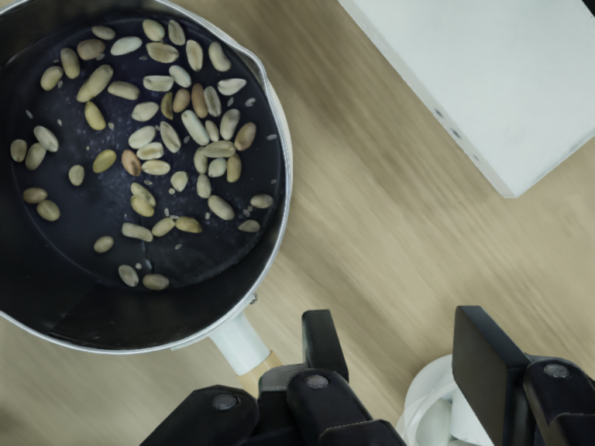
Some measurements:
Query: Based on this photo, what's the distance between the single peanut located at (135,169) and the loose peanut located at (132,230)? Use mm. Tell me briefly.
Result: Somewhere around 35 millimetres.
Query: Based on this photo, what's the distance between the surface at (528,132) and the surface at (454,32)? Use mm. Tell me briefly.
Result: Somewhere around 57 millimetres.
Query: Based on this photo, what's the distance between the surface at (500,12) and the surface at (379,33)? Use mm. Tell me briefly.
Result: Somewhere around 54 millimetres.
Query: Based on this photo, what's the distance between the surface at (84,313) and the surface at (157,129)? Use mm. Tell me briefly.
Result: Somewhere around 105 millimetres.
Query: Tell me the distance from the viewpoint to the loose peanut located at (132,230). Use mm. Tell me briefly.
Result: Somewhere near 350 millimetres.
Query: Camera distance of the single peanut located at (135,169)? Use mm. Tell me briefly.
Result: Close to 340 millimetres.
